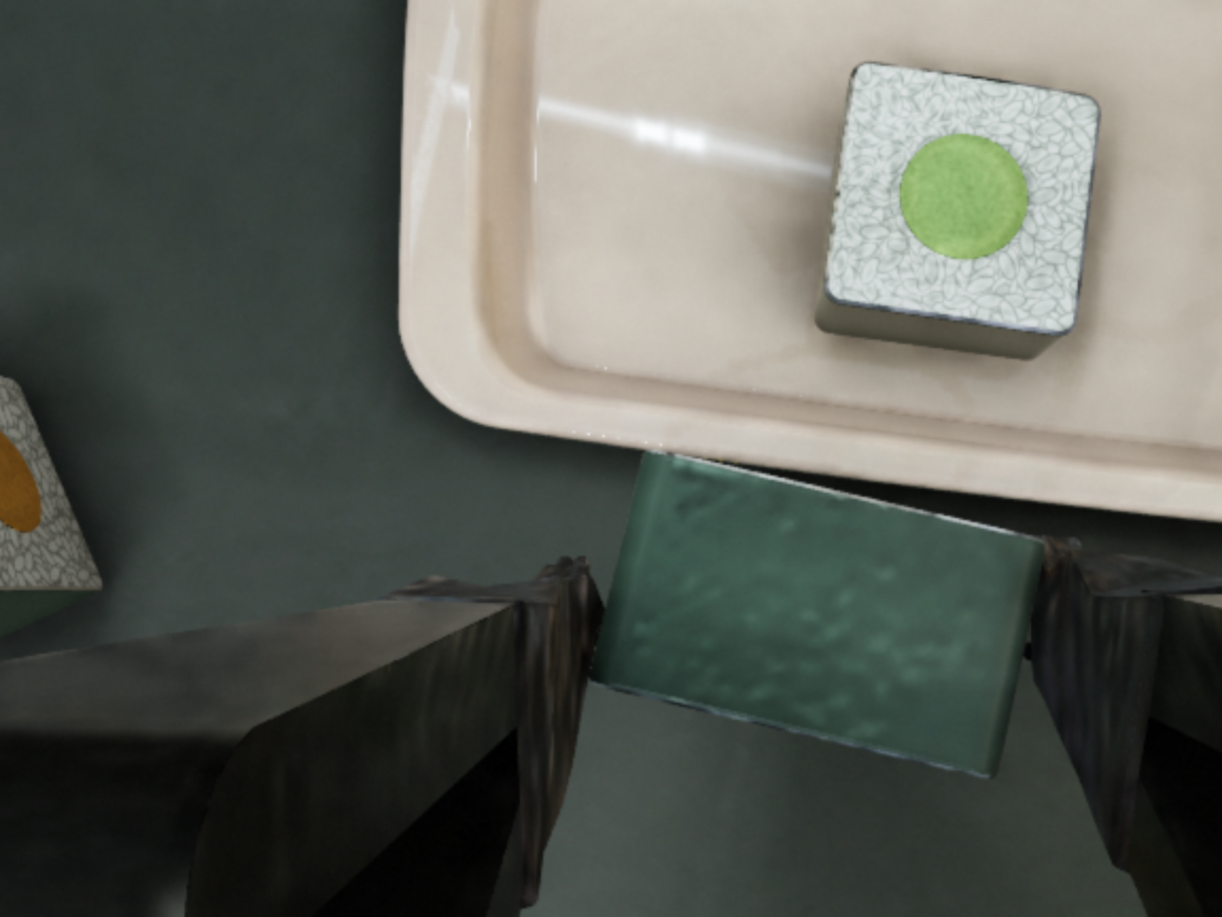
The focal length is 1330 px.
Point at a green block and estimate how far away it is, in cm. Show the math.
Location: (902, 614)
Edges: (615, 566), (1022, 660)
Apparent size = sqrt((1022 - 615)^2 + (660 - 566)^2) = 418 px
Physical size: about 3.6 cm
Depth = focal length * physical size / apparent size = 1330 * 3.6 / 418 = 11.5 cm
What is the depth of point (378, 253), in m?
0.217
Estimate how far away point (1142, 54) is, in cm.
22.0
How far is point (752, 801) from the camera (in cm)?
20.9
